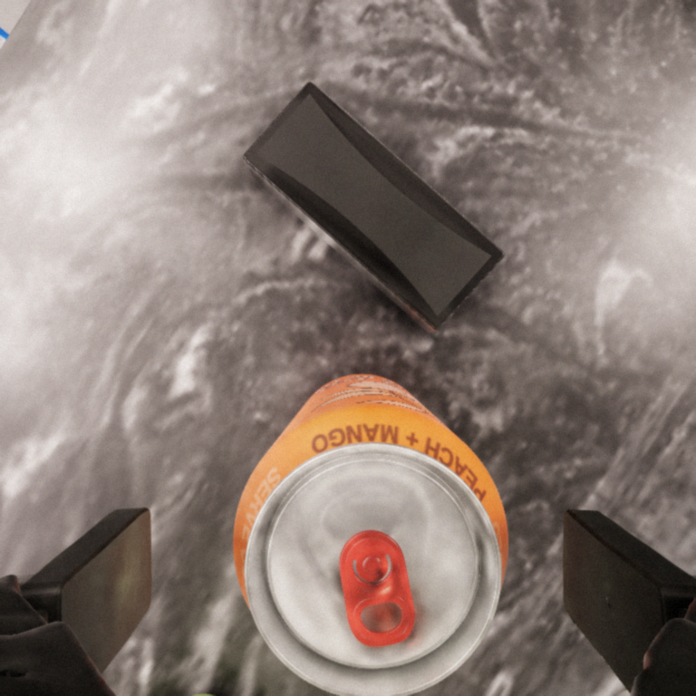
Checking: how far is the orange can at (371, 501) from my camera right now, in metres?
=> Around 0.118 m
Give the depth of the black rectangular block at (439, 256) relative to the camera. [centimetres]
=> Around 24.0 cm
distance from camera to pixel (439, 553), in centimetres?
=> Around 11.7 cm
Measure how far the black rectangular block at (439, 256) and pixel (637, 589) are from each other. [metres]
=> Around 0.174 m
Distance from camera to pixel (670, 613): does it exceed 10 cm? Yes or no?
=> No
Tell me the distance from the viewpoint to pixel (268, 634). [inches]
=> Around 4.5 in
